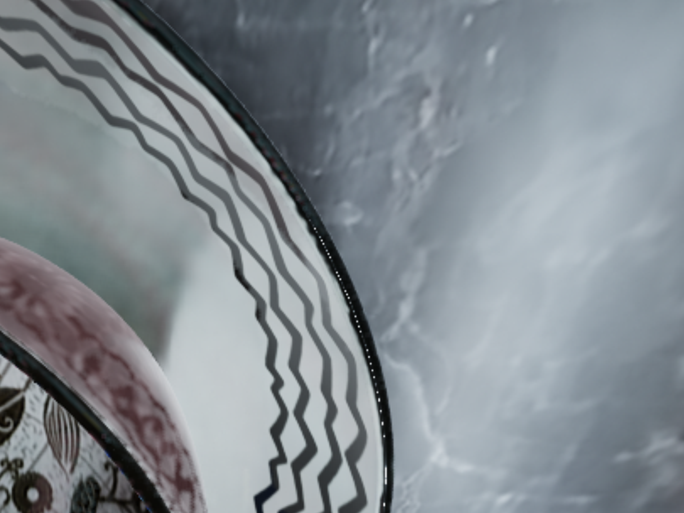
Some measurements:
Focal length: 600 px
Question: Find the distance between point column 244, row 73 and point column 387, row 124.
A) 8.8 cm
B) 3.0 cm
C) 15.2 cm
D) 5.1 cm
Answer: B

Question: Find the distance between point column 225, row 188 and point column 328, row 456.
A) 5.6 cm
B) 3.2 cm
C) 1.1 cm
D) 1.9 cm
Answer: A

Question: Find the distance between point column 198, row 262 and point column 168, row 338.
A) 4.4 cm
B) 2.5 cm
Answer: B

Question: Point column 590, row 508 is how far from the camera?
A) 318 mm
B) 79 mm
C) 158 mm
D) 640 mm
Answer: C

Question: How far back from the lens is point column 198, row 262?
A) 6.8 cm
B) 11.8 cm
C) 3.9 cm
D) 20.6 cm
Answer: B

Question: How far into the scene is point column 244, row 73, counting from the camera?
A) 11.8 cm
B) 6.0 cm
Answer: A

